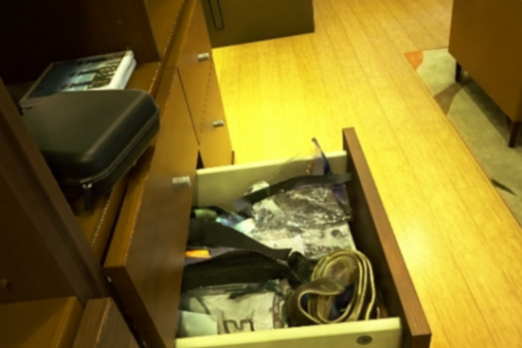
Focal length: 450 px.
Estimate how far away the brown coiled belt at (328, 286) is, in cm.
51.0
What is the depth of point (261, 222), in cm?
60.7
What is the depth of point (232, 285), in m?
0.484
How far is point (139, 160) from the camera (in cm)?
42.2
